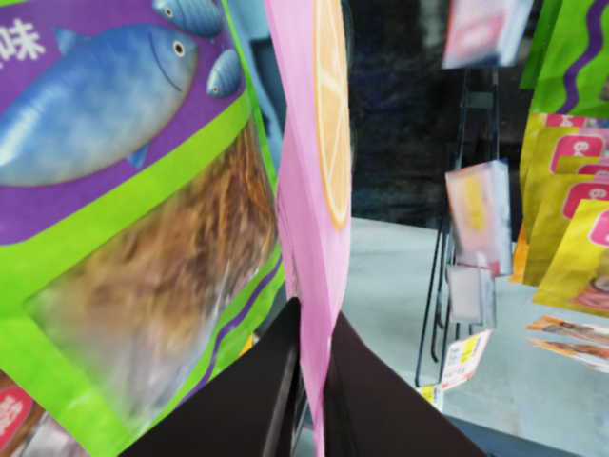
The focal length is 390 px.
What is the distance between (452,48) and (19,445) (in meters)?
0.263

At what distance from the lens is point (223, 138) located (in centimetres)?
17.7

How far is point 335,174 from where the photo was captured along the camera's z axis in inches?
2.56

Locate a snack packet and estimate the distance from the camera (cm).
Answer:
[579, 350], 43.3 cm

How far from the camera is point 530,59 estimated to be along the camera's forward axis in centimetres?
33.4

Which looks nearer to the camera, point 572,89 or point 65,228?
point 65,228

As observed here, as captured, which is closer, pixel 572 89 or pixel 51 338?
pixel 51 338

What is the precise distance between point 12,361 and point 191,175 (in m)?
0.087

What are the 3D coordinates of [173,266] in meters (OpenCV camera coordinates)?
(-0.056, 0.016, 0.166)

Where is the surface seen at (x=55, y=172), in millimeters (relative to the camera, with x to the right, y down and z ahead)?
(-75, -17, 117)

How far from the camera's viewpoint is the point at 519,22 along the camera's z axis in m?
0.189

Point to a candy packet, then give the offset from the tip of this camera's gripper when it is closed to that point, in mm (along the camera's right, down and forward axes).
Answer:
(322, 185), offset (0, -32, -61)

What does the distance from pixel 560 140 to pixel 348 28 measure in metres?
0.271

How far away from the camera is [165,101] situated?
145 mm

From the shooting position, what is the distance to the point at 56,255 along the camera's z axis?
0.401 ft

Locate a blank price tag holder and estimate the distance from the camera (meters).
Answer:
(464, 289), 0.315 meters

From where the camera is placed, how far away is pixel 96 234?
0.133 metres

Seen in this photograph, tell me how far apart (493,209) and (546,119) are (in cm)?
26.9

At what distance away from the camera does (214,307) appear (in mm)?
204

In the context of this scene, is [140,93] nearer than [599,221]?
Yes
